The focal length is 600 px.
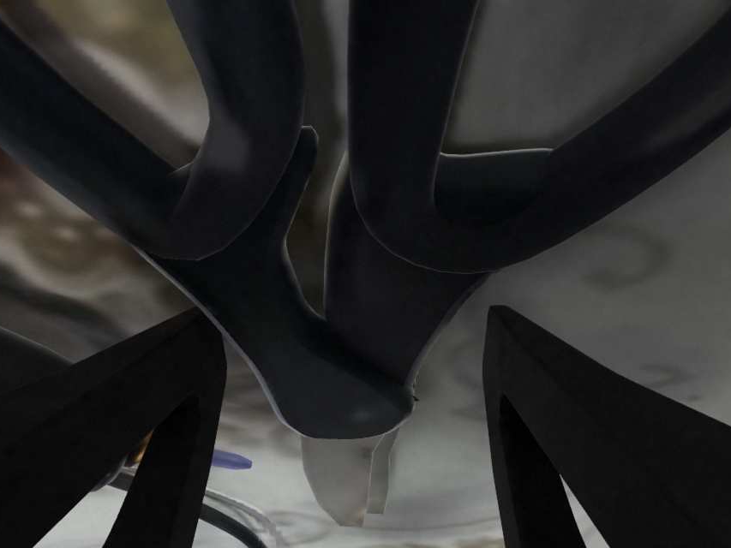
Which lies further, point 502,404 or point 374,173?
point 502,404

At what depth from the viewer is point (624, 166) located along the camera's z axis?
2.38 inches

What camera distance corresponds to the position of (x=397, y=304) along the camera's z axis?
8.2 cm

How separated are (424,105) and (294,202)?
0.02m

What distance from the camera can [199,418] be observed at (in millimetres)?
87

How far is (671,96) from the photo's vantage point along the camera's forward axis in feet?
0.19

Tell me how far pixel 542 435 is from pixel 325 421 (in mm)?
48

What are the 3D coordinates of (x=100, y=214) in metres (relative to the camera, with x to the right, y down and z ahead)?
(-0.029, -0.006, 0.066)

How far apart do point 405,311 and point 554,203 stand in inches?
1.05

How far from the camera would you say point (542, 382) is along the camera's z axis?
65 millimetres

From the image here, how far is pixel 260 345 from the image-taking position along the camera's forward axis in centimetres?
8.7

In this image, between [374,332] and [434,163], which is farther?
[374,332]

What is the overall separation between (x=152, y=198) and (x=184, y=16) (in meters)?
0.02

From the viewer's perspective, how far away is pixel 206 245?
0.225 ft

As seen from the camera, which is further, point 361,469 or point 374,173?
point 361,469

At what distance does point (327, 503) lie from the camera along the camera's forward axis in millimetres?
154

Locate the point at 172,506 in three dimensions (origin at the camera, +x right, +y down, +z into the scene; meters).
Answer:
(-0.025, 0.031, 0.080)
